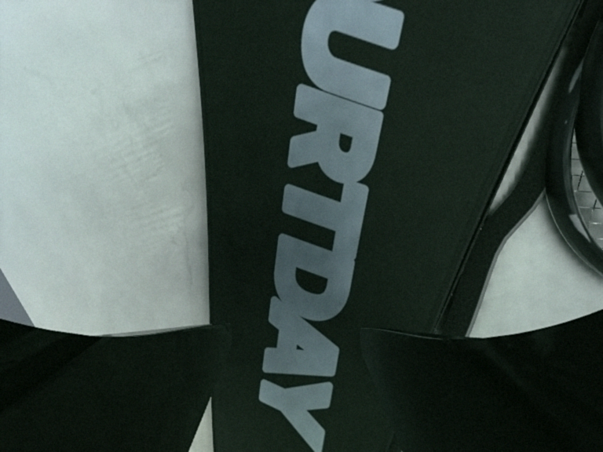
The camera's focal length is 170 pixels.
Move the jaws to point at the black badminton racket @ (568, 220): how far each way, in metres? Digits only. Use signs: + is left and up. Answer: [-0.150, 0.051]
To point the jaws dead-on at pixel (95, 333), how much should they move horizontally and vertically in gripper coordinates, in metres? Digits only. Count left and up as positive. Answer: [0.158, -0.044]
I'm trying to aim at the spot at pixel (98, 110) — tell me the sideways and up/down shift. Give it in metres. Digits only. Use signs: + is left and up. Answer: [0.128, 0.116]
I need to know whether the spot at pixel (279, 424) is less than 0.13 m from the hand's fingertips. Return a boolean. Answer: true
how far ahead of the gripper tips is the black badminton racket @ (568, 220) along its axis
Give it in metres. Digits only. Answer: 0.017
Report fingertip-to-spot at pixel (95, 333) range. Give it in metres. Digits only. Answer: 0.168
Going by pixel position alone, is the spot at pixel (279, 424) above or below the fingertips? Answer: below
